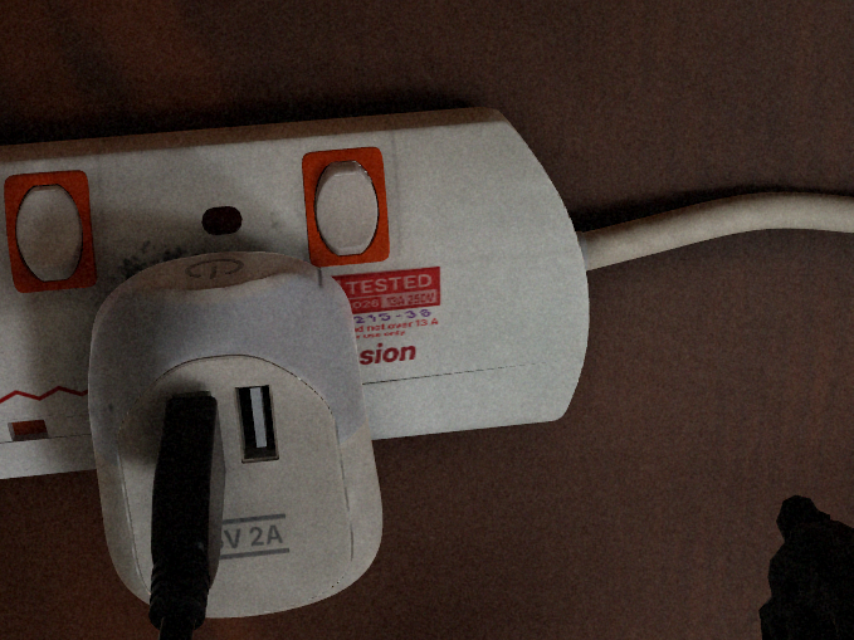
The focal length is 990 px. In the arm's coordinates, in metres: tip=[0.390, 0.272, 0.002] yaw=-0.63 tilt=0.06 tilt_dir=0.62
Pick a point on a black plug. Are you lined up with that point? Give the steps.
Black plug: pixel (177, 570)
Going straight down, the gripper lands at: (315, 306)
Offset right in the picture ≈ -0.021 m
Offset up in the picture ≈ -0.017 m
Picture right, in the arm's axes = (cos(yaw), sin(yaw)) = (cos(-0.63), sin(-0.63)) = (0.808, -0.589)
Picture up, in the arm's axes = (-sin(yaw), cos(yaw)) = (0.589, 0.808)
Move = offset right × picture right + offset up × picture up = -0.021 × (0.808, -0.589) + (-0.017) × (0.589, 0.808) = (-0.027, -0.001) m
New position = tip + move = (0.390, 0.272) + (-0.027, -0.001) = (0.363, 0.271) m
Distance to move = √((-0.027)² + (-0.001)²) = 0.027 m
Lined up (within 0.02 m)? 0.027 ≥ 0.02, so no
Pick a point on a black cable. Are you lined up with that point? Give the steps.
Black cable: pixel (183, 623)
Going straight down, the gripper lands at: (315, 306)
Offset right in the picture ≈ -0.020 m
Offset up in the picture ≈ -0.020 m
Picture right, in the arm's axes = (cos(yaw), sin(yaw)) = (cos(-0.63), sin(-0.63)) = (0.808, -0.589)
Picture up, in the arm's axes = (-sin(yaw), cos(yaw)) = (0.589, 0.808)
Move = offset right × picture right + offset up × picture up = -0.020 × (0.808, -0.589) + (-0.020) × (0.589, 0.808) = (-0.028, -0.004) m
New position = tip + move = (0.390, 0.272) + (-0.028, -0.004) = (0.362, 0.268) m
Distance to move = √((-0.028)² + (-0.004)²) = 0.028 m
Lined up (within 0.02 m)? 0.028 ≥ 0.02, so no
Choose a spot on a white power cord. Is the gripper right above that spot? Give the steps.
White power cord: pixel (774, 204)
Going straight down, the gripper lands at: (315, 306)
Offset right in the picture ≈ 0.101 m
Offset up in the picture ≈ -0.004 m
Picture right, in the arm's axes = (cos(yaw), sin(yaw)) = (cos(-0.63), sin(-0.63)) = (0.808, -0.589)
Picture up, in the arm's axes = (-sin(yaw), cos(yaw)) = (0.589, 0.808)
Move = offset right × picture right + offset up × picture up = 0.101 × (0.808, -0.589) + (-0.004) × (0.589, 0.808) = (0.079, -0.063) m
New position = tip + move = (0.390, 0.272) + (0.079, -0.063) = (0.469, 0.209) m
Distance to move = √(0.079² + (-0.063)²) = 0.101 m
Lined up (within 0.02 m)? 0.101 ≥ 0.02, so no
